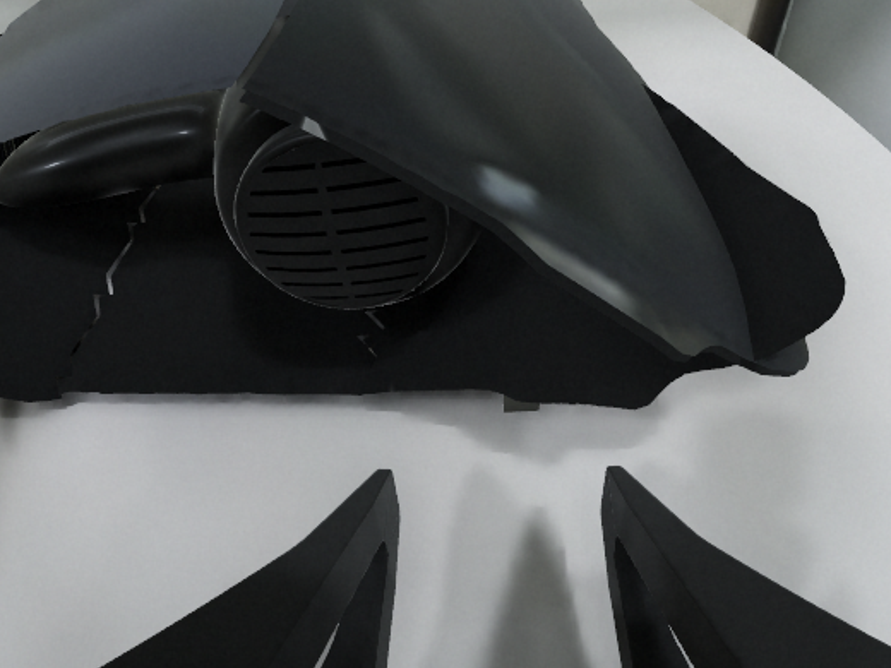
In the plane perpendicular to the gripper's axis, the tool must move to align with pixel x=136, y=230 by 6 in left and 1 in up.
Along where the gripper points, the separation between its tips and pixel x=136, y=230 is 5 in.
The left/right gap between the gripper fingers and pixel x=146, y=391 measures 5 in left.
